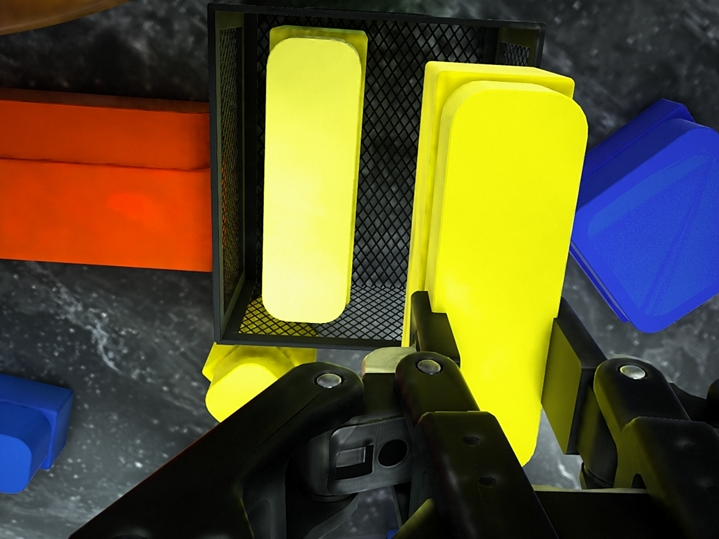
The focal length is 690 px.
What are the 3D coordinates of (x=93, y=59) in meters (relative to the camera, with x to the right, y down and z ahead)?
(-0.101, -0.080, 0.262)

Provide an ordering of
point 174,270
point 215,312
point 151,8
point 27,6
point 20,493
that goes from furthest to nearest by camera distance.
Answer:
point 20,493 > point 174,270 > point 151,8 > point 215,312 > point 27,6

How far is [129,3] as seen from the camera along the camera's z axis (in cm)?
25.5

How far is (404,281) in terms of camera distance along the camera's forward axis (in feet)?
0.968

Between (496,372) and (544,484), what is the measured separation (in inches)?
7.80

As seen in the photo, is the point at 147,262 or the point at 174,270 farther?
the point at 174,270

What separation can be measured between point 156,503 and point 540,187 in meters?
0.097

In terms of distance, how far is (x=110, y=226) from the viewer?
25.2 cm

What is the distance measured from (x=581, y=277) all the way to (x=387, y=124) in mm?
106

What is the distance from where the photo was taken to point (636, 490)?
0.328 feet

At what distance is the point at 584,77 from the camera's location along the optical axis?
0.266 metres

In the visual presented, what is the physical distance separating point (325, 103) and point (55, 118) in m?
0.100

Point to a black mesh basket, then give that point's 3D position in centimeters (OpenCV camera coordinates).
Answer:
(246,147), at (-4.4, -4.8, 27.2)

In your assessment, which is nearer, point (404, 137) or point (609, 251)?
point (609, 251)

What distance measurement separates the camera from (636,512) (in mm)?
94

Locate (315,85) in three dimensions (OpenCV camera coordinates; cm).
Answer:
(-1.3, -5.5, 20.7)

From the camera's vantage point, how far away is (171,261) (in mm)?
257

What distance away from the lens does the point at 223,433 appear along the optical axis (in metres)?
0.104
